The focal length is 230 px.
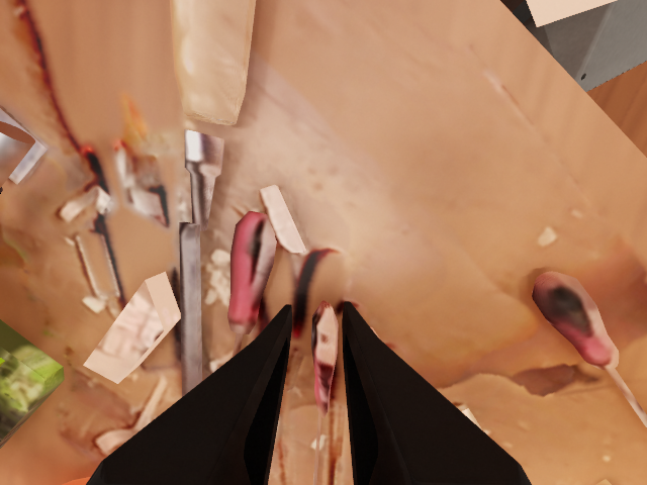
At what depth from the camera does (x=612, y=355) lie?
0.358 feet

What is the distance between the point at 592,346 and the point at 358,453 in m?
0.124

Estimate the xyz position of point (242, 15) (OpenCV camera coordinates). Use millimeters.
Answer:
(-29, -82, 81)

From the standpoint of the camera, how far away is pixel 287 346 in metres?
0.099

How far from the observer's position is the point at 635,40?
0.433 m

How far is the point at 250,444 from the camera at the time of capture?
77mm

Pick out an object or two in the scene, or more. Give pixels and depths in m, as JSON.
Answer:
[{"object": "wooden offcut", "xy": [136, 327], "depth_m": 0.104}, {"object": "wooden handled chisel", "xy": [225, 55], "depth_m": 0.081}]

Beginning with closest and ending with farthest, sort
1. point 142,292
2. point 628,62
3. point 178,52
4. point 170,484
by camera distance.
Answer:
point 170,484 → point 178,52 → point 142,292 → point 628,62

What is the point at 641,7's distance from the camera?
398 mm

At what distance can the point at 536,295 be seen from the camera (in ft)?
0.353

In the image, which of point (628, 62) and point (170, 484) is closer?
point (170, 484)

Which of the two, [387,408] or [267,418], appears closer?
[387,408]

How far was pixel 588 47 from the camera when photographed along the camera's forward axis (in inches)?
16.69

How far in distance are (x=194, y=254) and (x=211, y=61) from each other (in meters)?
0.074

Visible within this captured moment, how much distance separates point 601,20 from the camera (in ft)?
1.311

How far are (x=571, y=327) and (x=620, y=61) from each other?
28.16 inches

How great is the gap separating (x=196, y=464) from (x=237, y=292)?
0.075 m

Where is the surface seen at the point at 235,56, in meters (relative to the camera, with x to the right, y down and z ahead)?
(-0.033, -0.069, 0.083)
